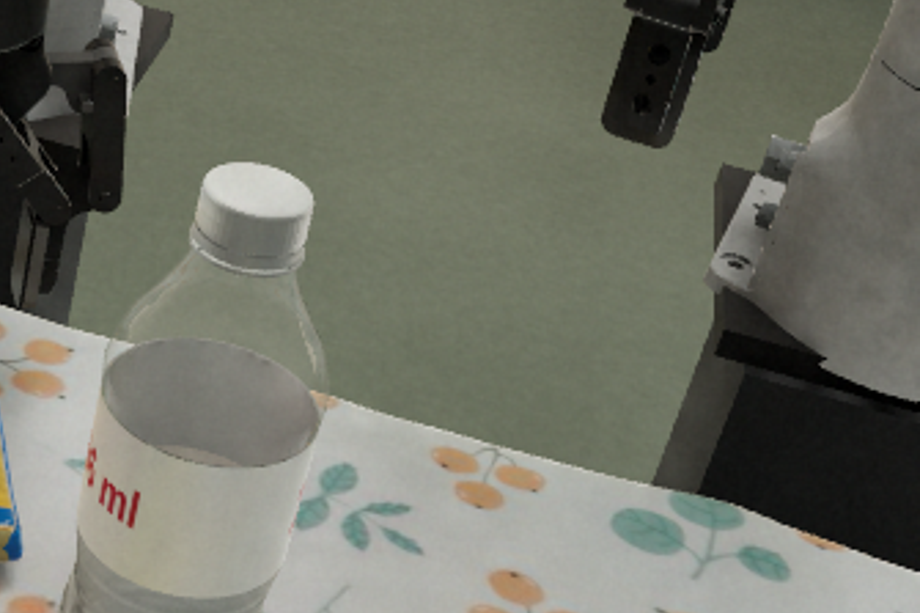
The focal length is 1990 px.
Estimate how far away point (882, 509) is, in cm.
98.5
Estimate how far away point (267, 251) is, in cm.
53.5
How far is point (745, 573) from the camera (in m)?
0.81
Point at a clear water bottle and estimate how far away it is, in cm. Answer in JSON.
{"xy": [179, 402], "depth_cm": 54.5}
